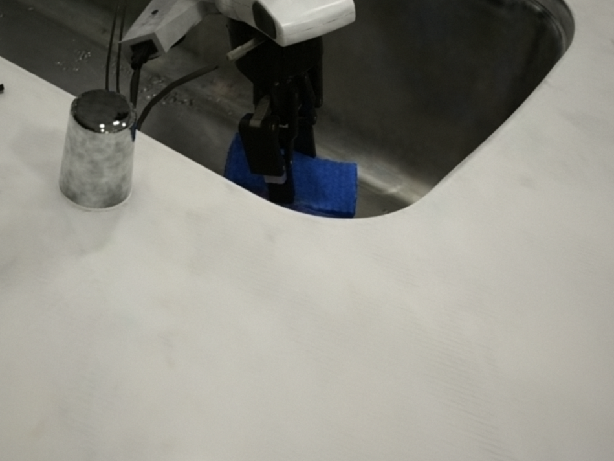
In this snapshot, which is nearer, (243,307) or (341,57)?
(243,307)

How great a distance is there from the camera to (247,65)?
113.5cm

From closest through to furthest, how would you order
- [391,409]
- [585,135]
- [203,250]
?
1. [391,409]
2. [203,250]
3. [585,135]

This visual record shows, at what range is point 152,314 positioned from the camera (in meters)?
0.834

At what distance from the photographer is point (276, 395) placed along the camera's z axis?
0.804 metres

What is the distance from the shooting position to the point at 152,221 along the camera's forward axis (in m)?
0.896

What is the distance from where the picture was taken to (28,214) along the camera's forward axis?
88.0cm

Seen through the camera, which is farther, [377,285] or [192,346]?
[377,285]

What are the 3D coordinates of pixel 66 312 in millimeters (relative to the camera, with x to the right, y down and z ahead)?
(-138, 47, 823)

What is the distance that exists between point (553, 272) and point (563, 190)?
89 mm

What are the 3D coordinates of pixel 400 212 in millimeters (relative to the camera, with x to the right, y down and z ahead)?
(61, -12, 946)

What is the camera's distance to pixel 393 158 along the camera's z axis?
135.9cm

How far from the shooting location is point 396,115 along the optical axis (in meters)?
1.347

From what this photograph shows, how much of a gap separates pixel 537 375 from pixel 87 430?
26.9 centimetres

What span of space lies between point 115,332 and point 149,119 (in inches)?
22.98

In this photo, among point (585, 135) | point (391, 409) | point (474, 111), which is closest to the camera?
point (391, 409)

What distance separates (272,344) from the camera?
833mm

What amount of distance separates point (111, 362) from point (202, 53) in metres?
0.672

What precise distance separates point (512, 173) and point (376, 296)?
17.6 cm

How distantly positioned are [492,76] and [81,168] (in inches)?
20.18

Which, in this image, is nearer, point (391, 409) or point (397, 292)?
point (391, 409)

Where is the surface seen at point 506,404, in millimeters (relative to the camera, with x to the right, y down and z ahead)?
(115, 99, 832)

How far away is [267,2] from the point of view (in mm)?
1060
